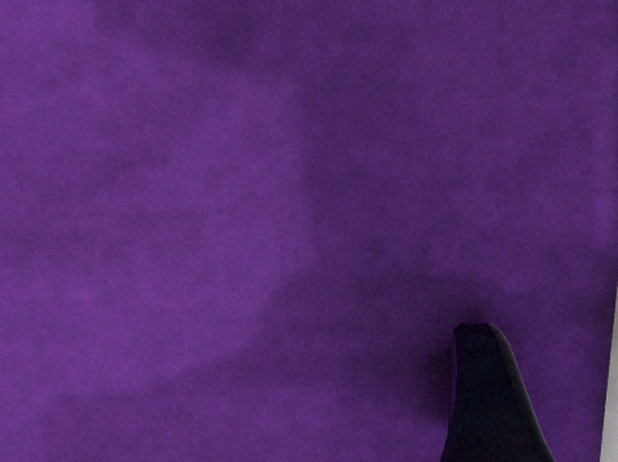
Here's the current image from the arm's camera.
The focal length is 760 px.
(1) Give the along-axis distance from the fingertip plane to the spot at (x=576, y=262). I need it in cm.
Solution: 0.6 centimetres
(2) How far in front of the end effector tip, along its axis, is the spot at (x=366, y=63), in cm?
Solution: 0.5 centimetres
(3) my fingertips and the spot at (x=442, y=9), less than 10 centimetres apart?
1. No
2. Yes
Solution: 2.
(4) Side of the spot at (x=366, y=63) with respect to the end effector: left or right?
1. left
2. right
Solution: 1.
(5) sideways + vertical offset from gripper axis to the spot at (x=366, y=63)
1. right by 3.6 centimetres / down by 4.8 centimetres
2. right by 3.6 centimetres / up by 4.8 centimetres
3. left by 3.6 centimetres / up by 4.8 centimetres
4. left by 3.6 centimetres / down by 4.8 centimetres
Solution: 3.
